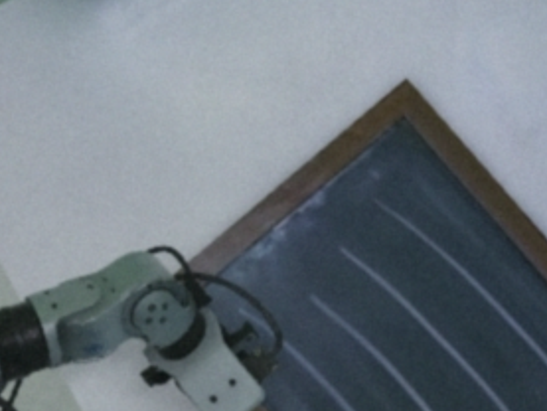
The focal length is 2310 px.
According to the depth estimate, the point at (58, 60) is 2.02 m from the camera.
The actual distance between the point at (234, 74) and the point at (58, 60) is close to 0.15 m.
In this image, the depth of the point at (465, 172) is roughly 1.97 m.
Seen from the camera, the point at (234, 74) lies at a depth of 2.01 m.
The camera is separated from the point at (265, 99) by 2.00 m.
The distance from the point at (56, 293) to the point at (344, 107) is 0.34 m.
